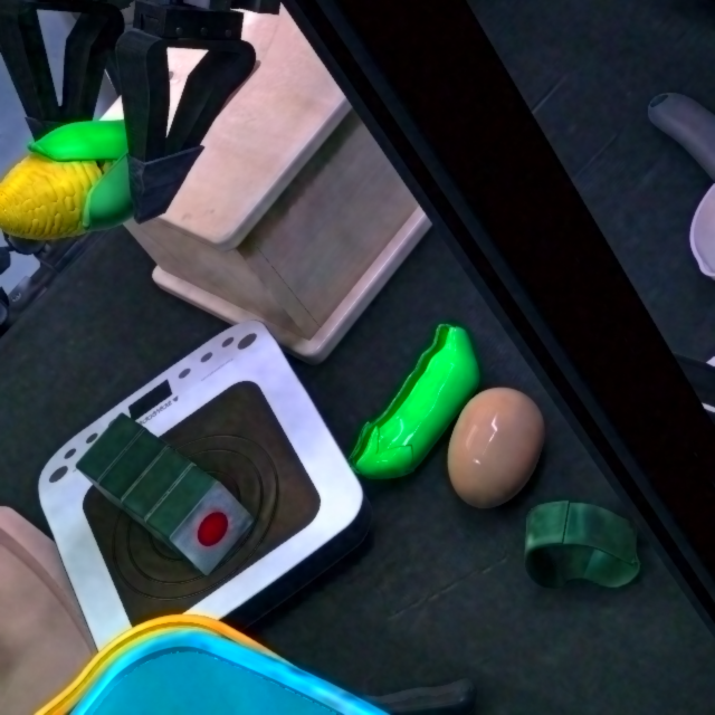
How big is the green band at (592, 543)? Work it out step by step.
Real span ~ 5.1 cm
Opposite edges: (525, 545), (635, 543)
Apparent span = sqrt((635 - 525)**2 + (545 - 543)**2) = 110 px
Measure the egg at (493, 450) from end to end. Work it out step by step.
Real span ~ 6.0 cm
Opposite edges: (475, 507), (514, 389)
Apparent span = sqrt((514 - 475)**2 + (507 - 389)**2) = 124 px
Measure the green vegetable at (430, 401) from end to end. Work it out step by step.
Real span ~ 8.4 cm
Opposite edges: (372, 479), (472, 346)
Apparent span = sqrt((472 - 372)**2 + (479 - 346)**2) = 166 px
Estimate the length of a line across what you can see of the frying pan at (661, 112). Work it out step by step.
Real span ~ 2.3 cm
Opposite edges: (680, 143), (710, 112)
Apparent span = sqrt((710 - 680)**2 + (143 - 112)**2) = 43 px
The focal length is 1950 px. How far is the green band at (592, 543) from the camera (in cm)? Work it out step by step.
Distance = focal length * real span / apparent span = 1950 * 5.1 / 110 = 90.4 cm
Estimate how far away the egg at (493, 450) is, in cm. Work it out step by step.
Distance = focal length * real span / apparent span = 1950 * 6.0 / 124 = 94.4 cm
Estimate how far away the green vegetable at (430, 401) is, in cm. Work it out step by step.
Distance = focal length * real span / apparent span = 1950 * 8.4 / 166 = 98.7 cm
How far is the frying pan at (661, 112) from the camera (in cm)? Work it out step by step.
Distance = focal length * real span / apparent span = 1950 * 2.3 / 43 = 104.3 cm
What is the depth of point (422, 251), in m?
1.076
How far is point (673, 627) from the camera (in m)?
0.866
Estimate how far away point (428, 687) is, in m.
0.893
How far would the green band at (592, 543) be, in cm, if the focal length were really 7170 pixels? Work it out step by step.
Distance = focal length * real span / apparent span = 7170 * 5.1 / 110 = 332.4 cm
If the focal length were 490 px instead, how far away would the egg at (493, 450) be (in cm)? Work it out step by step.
Distance = focal length * real span / apparent span = 490 * 6.0 / 124 = 23.7 cm
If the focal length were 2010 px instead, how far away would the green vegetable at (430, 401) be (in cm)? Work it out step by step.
Distance = focal length * real span / apparent span = 2010 * 8.4 / 166 = 101.7 cm
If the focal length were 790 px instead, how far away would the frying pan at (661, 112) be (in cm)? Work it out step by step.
Distance = focal length * real span / apparent span = 790 * 2.3 / 43 = 42.3 cm
